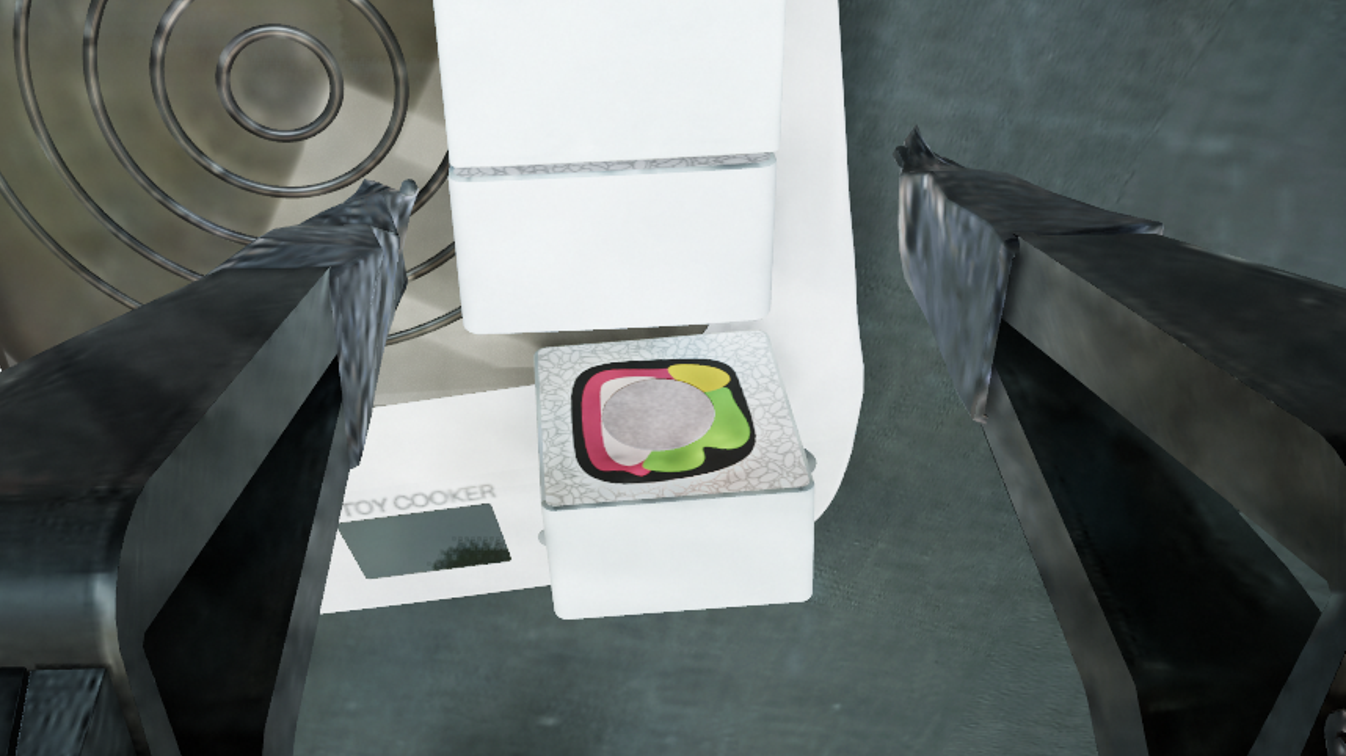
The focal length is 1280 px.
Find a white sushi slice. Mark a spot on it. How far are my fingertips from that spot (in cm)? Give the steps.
Where the fingertips would meet: at (652, 196), depth: about 15.2 cm
White sushi slice: at (691, 450), depth: about 17.5 cm
Forward = object depth - fingertip depth = 17.5 - 15.2 = 2.3 cm
Right of the fingertips: about 0.7 cm
Down from the fingertips: about 3.4 cm
Distance = sqrt(forward^2 + right^2 + down^2) = sqrt(2.3^2 + 0.7^2 + 3.4^2) = 4.2 cm
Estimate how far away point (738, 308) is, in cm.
15.2
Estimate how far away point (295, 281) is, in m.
0.12
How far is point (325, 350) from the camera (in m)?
0.12
